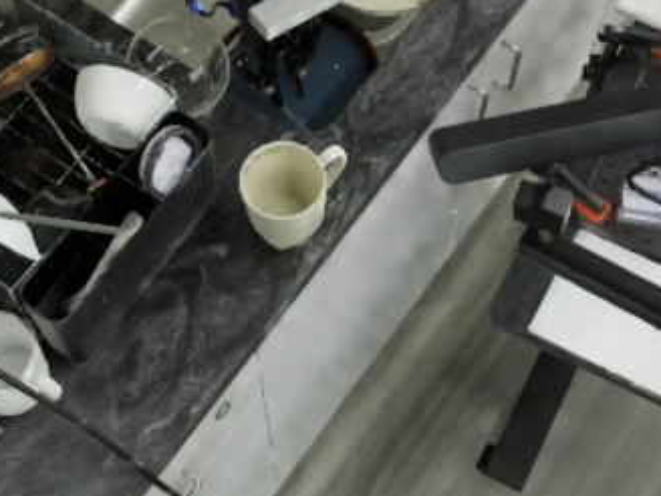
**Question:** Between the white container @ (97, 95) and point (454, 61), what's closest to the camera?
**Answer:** the white container @ (97, 95)

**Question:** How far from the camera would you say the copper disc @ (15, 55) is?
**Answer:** 4.4 ft

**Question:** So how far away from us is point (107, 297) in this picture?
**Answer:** 4.3 ft

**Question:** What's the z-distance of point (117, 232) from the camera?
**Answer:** 4.1 ft

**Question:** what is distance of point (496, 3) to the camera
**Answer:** 5.2 ft

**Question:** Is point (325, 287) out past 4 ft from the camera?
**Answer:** yes

